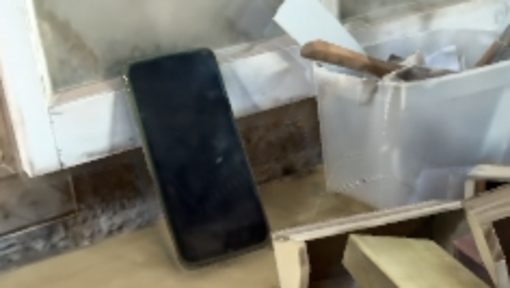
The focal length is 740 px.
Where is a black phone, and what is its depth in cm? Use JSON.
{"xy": [182, 144], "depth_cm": 56.4}
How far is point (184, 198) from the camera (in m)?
0.56
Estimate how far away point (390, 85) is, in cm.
53.0
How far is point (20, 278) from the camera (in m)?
0.58
